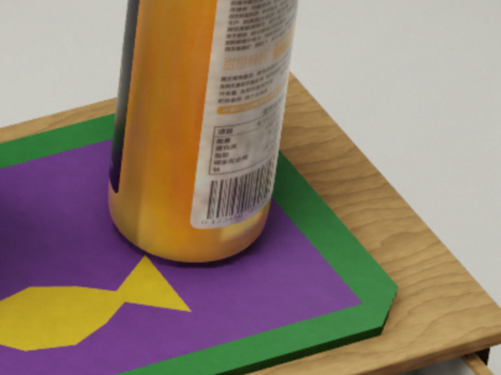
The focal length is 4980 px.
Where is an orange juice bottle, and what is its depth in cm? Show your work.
Pixel: (179, 150)
Opposite edges: (117, 92), (284, 110)
Apparent size = √((284 - 117)² + (110 - 92)²) = 168 px
Real size ≈ 5.3 cm
Depth = focal length × real size / apparent size = 4980 × 5.3 / 168 = 157.1 cm
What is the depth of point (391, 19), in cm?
188.8
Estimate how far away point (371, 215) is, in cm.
163.3
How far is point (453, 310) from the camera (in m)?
1.599
